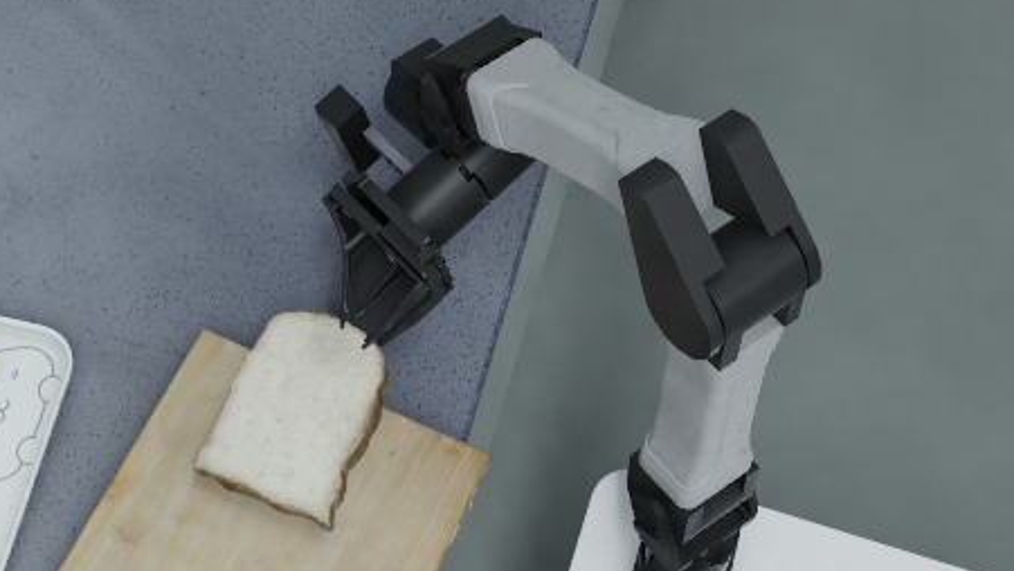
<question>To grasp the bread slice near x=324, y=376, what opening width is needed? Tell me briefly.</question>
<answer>Close to 0.3 ft.</answer>
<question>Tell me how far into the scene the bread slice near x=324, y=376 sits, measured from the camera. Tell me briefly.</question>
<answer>4.7 ft, roughly.</answer>
